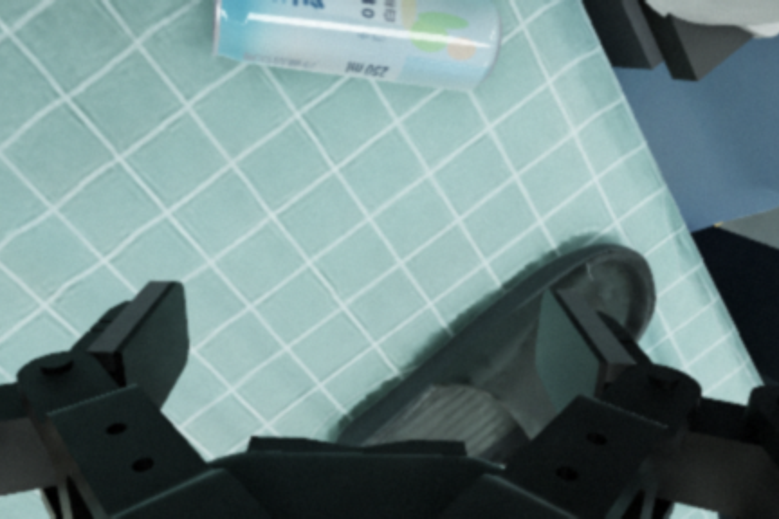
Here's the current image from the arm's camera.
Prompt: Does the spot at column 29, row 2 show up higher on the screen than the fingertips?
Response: yes

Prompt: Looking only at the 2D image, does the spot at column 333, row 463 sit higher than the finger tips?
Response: no

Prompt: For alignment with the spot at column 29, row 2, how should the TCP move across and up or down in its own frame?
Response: 0.169 meters left, 0.080 meters up

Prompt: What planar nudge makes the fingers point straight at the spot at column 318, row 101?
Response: 0.029 meters left, 0.029 meters up

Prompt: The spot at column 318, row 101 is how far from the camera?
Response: 0.356 meters

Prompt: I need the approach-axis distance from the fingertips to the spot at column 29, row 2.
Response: 0.189 meters

